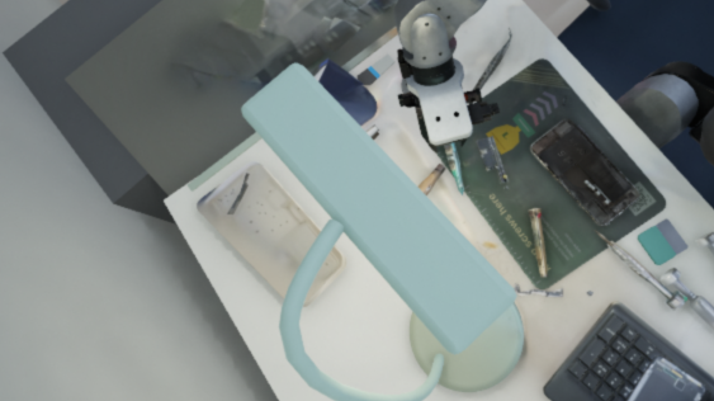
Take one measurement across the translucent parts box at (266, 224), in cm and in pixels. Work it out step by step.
True size ≈ 10.1 cm
Edge pixels: (238, 252), (294, 198)
Size in pixels = √((294 − 238)² + (252 − 198)²) = 78 px
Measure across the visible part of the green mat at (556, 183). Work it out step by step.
True size ≈ 26.0 cm
Edge pixels: (489, 93), (605, 249)
Size in pixels = √((605 − 489)² + (249 − 93)²) = 194 px
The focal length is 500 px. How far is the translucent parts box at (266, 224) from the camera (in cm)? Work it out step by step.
Depth = focal length × true size / size in pixels = 500 × 10.1 / 78 = 64.7 cm
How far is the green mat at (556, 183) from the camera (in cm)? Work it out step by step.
Depth = focal length × true size / size in pixels = 500 × 26.0 / 194 = 67.0 cm
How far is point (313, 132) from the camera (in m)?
0.334
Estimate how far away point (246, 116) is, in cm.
34.3
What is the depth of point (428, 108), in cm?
53.7
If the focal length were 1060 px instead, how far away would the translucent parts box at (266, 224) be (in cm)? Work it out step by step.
Depth = focal length × true size / size in pixels = 1060 × 10.1 / 78 = 137.3 cm
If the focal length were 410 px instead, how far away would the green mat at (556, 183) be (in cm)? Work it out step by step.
Depth = focal length × true size / size in pixels = 410 × 26.0 / 194 = 54.9 cm
